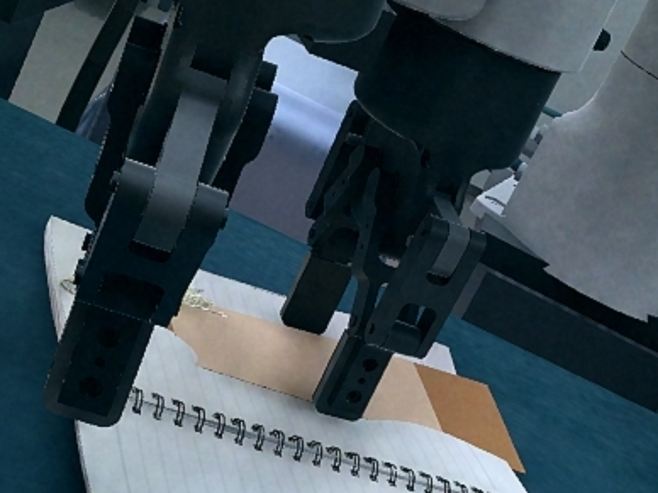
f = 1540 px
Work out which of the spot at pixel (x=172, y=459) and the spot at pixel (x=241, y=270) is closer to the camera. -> the spot at pixel (x=172, y=459)
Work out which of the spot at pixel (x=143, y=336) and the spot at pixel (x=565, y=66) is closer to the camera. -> the spot at pixel (x=143, y=336)
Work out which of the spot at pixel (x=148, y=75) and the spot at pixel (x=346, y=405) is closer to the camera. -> the spot at pixel (x=148, y=75)
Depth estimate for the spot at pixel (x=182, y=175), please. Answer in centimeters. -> 34.5 cm
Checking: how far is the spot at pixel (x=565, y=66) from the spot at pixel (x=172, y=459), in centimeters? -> 21.3 cm
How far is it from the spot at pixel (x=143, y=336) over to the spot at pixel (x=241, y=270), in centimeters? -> 36.6 cm
